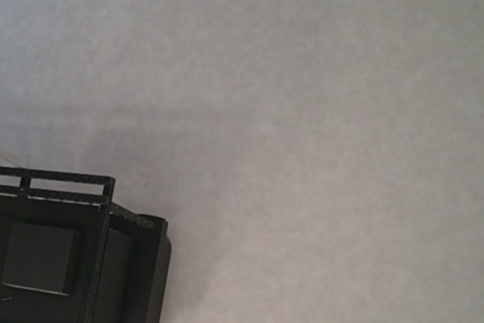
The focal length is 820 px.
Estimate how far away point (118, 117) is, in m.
3.896
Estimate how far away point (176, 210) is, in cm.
366.8
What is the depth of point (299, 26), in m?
3.628
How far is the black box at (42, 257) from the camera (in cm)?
315.1
